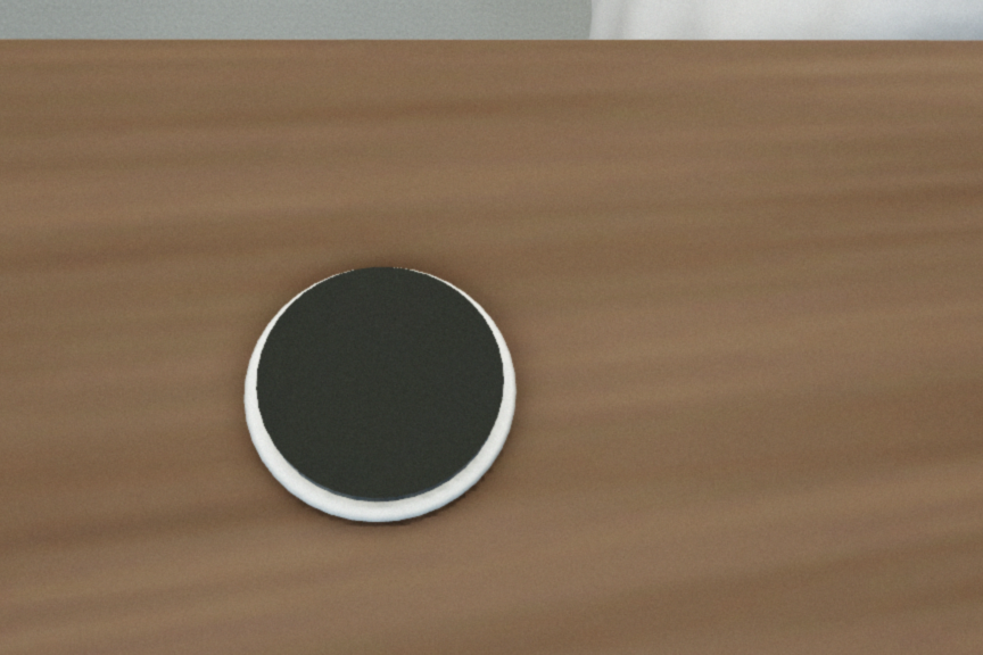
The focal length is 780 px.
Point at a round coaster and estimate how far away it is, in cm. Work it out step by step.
Position in the image: (422, 408)
Opposite edges: (244, 394), (516, 394)
Apparent span = 516 - 244 = 272 px
Real span ≈ 4.8 cm
Distance = focal length · real span / apparent span = 780 · 4.8 / 272 = 13.8 cm
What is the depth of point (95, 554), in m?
0.13
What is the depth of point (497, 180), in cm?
16.6
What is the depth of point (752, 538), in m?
0.14
